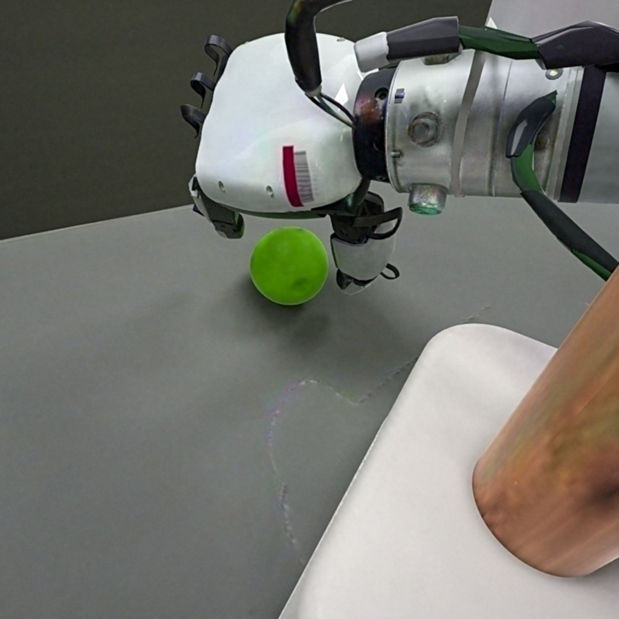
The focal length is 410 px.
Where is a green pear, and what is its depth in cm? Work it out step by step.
Pixel: (286, 254)
Edge pixels: (249, 265), (328, 265)
Span in the image = 328 - 249 = 79 px
True span ≈ 6.1 cm
Distance = focal length * true span / span in the image = 410 * 6.1 / 79 = 31.7 cm
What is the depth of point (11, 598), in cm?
18.7
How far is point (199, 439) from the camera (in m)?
0.250
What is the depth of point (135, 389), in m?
0.274
